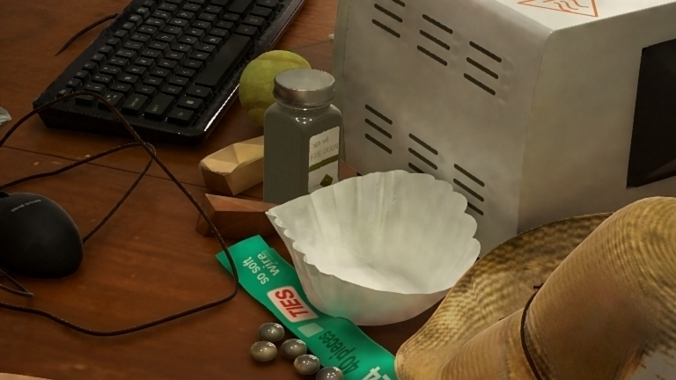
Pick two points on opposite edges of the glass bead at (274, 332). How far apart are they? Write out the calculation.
Physical size ≈ 1.7 cm
Opposite edges: (258, 332), (284, 332)
Size in pixels = 284 − 258 = 26 px
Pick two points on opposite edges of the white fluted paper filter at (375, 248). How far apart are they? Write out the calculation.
Physical size ≈ 12.0 cm
Opposite edges: (300, 279), (465, 213)
Size in pixels = √((465 − 300)² + (279 − 213)²) = 178 px
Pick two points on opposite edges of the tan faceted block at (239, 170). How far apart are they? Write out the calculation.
Physical size ≈ 3.5 cm
Opposite edges: (228, 146), (247, 189)
Size in pixels = √((247 − 228)² + (189 − 146)²) = 47 px
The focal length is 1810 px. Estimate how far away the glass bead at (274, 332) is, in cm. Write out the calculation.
Distance = focal length × physical size / size in pixels = 1810 × 1.7 / 26 = 118.3 cm
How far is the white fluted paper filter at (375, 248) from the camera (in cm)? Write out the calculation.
Distance = focal length × physical size / size in pixels = 1810 × 12.0 / 178 = 122.0 cm
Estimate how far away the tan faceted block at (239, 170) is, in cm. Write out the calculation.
Distance = focal length × physical size / size in pixels = 1810 × 3.5 / 47 = 134.8 cm
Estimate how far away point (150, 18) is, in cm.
158.7
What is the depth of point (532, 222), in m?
1.174
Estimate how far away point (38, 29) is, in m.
1.620
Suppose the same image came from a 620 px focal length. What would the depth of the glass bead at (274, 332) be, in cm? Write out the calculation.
Distance = focal length × physical size / size in pixels = 620 × 1.7 / 26 = 40.5 cm
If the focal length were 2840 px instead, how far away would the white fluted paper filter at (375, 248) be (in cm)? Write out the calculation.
Distance = focal length × physical size / size in pixels = 2840 × 12.0 / 178 = 191.5 cm
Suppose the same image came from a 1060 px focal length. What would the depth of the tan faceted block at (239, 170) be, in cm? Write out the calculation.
Distance = focal length × physical size / size in pixels = 1060 × 3.5 / 47 = 78.9 cm
